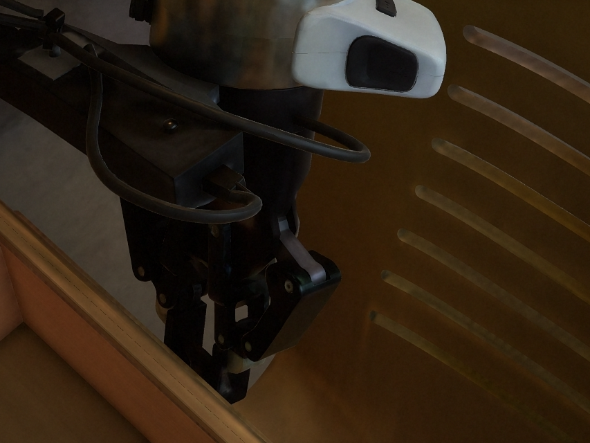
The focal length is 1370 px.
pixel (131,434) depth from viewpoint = 72 cm
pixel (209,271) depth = 64 cm
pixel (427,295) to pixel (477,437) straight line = 10 cm
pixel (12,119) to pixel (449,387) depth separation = 71 cm
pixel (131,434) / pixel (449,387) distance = 23 cm
